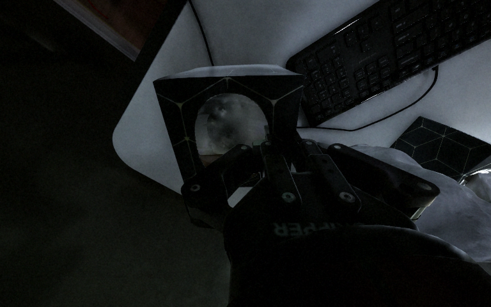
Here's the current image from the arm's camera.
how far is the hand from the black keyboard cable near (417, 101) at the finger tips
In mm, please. Approximately 327mm
